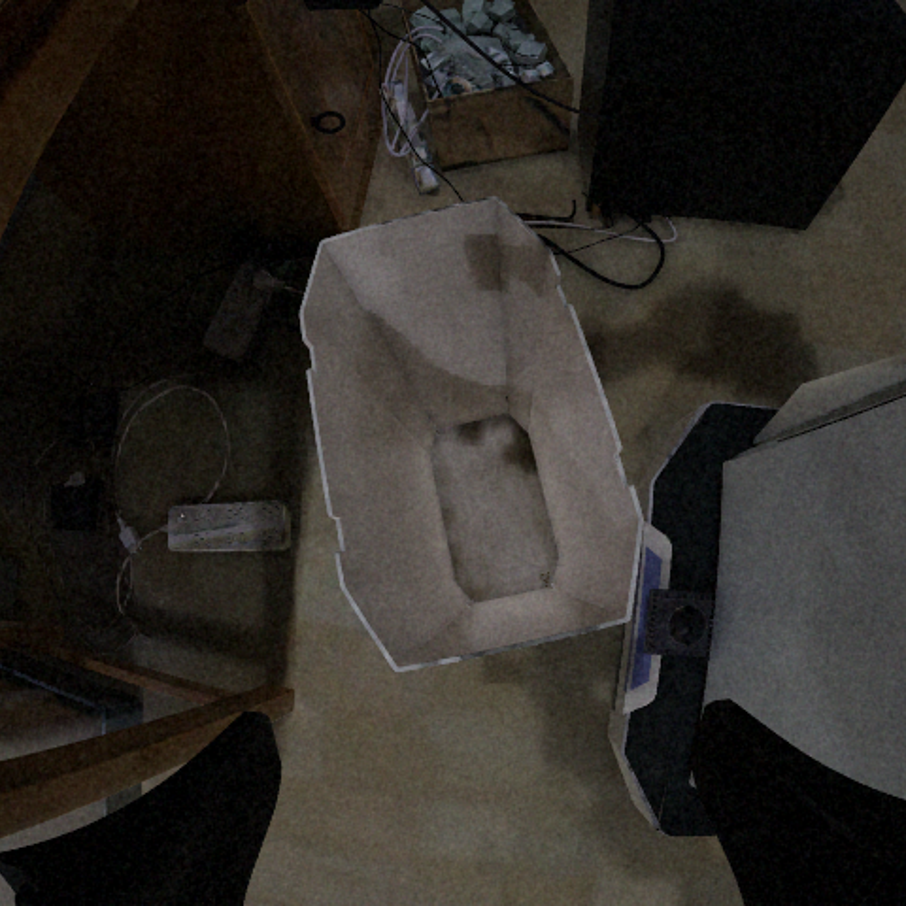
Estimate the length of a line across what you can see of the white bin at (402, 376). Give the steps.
Physical size ≈ 18.7 cm
Edge pixels: (319, 464), (605, 398)
Apparent size = √((605 - 319)² + (464 - 398)²) = 294 px
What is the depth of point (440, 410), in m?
0.755
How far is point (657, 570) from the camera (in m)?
0.607
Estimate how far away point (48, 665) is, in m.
0.802
